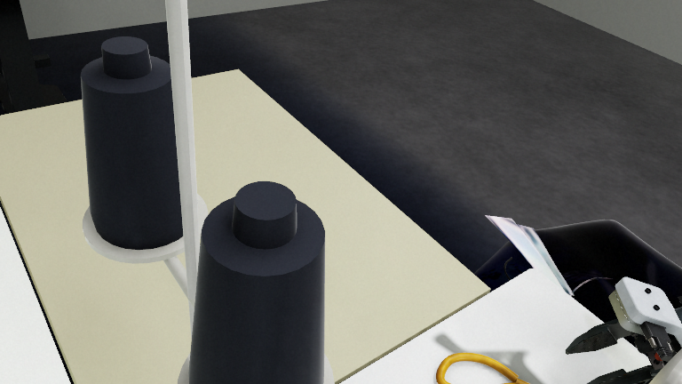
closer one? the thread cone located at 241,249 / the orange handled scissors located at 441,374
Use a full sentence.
In the comparison between the thread cone located at 241,249 and the orange handled scissors located at 441,374, the closer to the camera is the thread cone.
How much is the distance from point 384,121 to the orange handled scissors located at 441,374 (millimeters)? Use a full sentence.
Between point 384,121 and the orange handled scissors located at 441,374, the distance is 1983 millimetres.
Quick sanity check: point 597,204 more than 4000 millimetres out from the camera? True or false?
false
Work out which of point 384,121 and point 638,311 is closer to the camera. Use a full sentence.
Weighing point 384,121 against point 638,311 for camera distance, the nearer is point 638,311.
